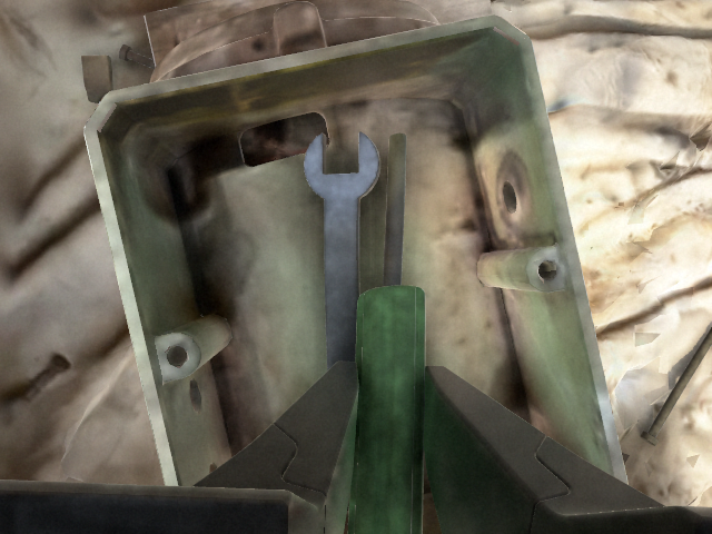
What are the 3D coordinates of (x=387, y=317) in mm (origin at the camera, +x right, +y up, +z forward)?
(6, -10, 107)

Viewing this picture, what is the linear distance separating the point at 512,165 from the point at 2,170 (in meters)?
0.242

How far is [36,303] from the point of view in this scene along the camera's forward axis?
251 millimetres

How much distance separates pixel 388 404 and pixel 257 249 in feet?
0.172

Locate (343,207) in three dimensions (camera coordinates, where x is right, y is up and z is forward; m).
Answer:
(-0.003, 0.013, 0.120)

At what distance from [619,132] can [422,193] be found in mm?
178

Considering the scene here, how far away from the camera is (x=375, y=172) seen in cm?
11.8

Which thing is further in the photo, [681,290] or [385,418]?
[681,290]

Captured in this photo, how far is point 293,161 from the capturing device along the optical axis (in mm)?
129

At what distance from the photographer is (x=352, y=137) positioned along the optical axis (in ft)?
0.426

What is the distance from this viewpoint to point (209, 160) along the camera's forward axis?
5.35 inches

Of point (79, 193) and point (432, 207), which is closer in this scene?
point (432, 207)

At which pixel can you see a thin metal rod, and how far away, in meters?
(668, 409), 0.270 meters

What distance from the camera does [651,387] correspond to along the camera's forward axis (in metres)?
0.284

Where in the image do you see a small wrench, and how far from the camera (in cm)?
(342, 203), 12.0 cm

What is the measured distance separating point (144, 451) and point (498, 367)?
205 millimetres

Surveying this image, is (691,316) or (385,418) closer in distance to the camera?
(385,418)

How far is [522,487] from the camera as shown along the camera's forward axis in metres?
0.064

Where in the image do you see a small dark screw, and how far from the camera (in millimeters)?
[125, 56], 258 millimeters

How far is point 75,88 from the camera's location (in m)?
0.257

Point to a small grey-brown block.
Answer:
(95, 67)
